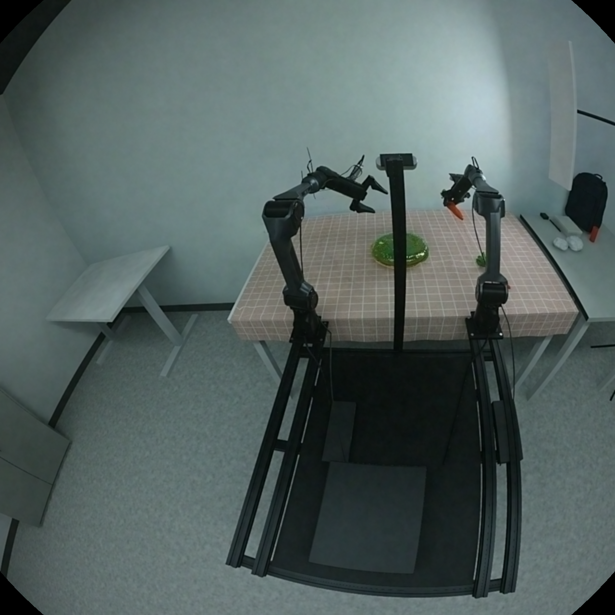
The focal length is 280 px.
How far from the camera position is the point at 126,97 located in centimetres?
109.3

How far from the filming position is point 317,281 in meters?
1.131

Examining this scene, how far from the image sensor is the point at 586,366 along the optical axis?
3.792 ft

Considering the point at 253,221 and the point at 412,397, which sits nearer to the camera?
the point at 412,397

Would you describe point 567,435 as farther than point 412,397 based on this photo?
Yes

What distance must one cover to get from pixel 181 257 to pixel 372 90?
5.689ft

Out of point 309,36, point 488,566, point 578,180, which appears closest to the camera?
point 488,566

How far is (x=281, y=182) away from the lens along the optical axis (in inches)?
57.07

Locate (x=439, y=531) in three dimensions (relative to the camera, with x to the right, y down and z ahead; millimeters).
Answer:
(310, 524, 454)

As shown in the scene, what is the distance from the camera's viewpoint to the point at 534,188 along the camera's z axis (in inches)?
43.54

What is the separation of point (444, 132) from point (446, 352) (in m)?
1.058

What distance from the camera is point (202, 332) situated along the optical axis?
2201mm

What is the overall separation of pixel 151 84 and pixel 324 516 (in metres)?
2.035

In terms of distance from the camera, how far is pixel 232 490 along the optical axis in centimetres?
124.6

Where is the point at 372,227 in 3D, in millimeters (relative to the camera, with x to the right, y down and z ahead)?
(330, -405, 1350)

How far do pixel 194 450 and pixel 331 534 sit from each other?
129.4 cm

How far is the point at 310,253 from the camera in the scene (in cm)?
129.5
